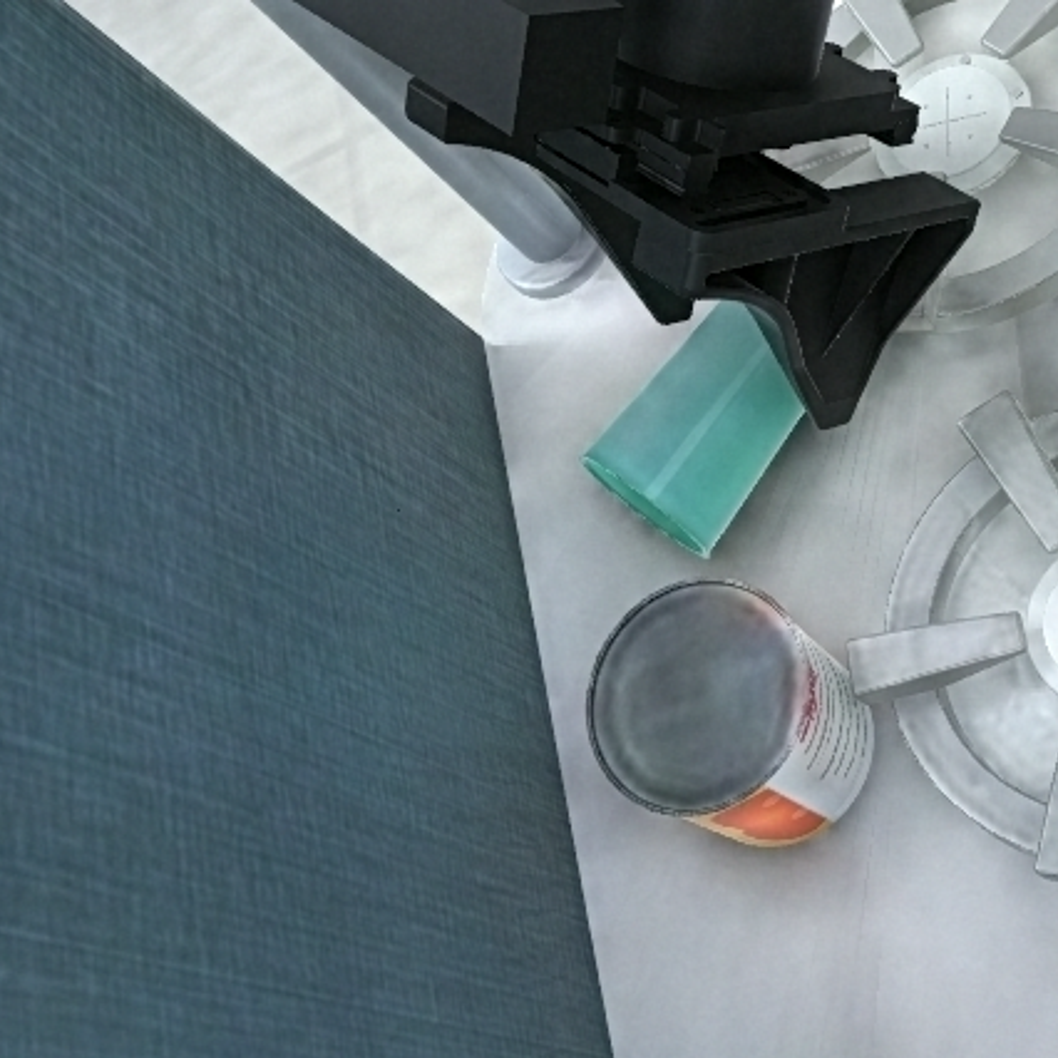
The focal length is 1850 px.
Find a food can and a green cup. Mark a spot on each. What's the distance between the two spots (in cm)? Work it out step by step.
Food can: pixel (714, 711), depth ~ 47.9 cm
Green cup: pixel (736, 401), depth ~ 52.6 cm
Difference in the image plane ~ 8.4 cm
Depth difference = 52.6 - 47.9 = 4.7 cm
Distance = sqrt(difference in the image plane**2 + depth difference**2) = sqrt(8.4**2 + 4.7**2) = 9.6 cm
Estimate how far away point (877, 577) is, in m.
0.530
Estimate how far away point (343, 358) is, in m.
0.527
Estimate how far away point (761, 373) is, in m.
0.528
